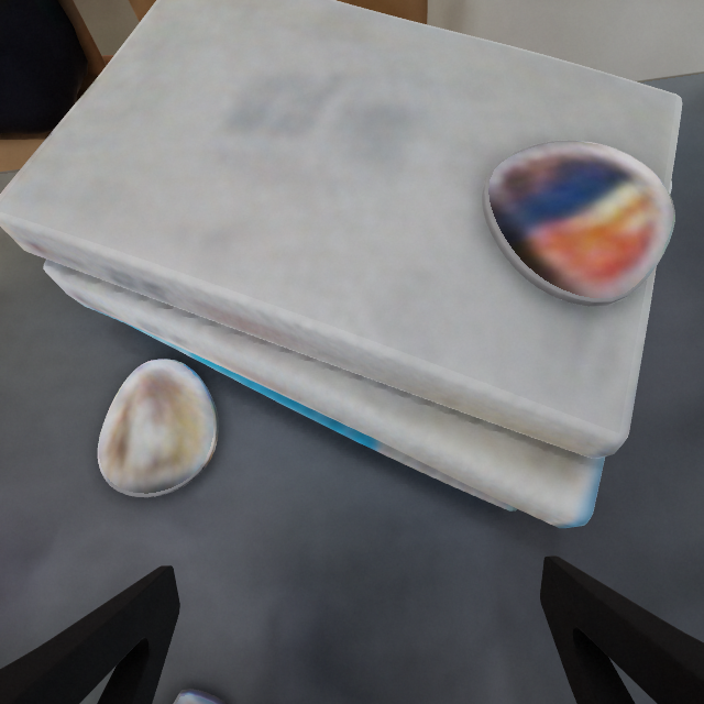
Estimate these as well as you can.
Between the small cream oval trinket at 174,422 and the spot at pixel 702,649, the one that lies farther from the camera is the small cream oval trinket at 174,422.
In this image, the depth of the spot at pixel 667,528 is roughly 18.5 centimetres.
Between the spot at pixel 688,151 and the spot at pixel 78,54, the object deeper in the scene is the spot at pixel 78,54.
Measured from the camera, the spot at pixel 348,673 is 16.7 centimetres away.
The z-distance from the camera to the spot at pixel 424,246 is 14.0 centimetres.
The image puts the spot at pixel 166,450 at a depth of 19.1 centimetres.
